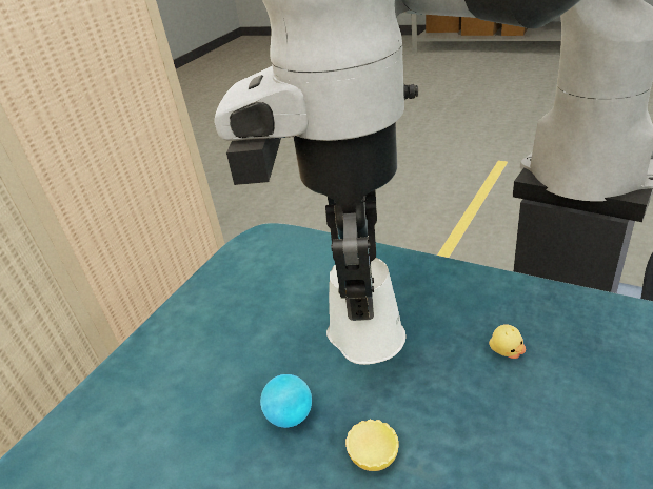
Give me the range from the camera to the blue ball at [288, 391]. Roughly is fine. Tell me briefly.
Depth: 20 inches.
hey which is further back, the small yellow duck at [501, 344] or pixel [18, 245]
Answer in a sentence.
It's pixel [18, 245].
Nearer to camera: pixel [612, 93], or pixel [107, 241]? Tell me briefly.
pixel [612, 93]
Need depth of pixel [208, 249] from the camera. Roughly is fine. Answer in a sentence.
It's about 62 inches away.
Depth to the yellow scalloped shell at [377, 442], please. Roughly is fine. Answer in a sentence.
That's 19 inches.
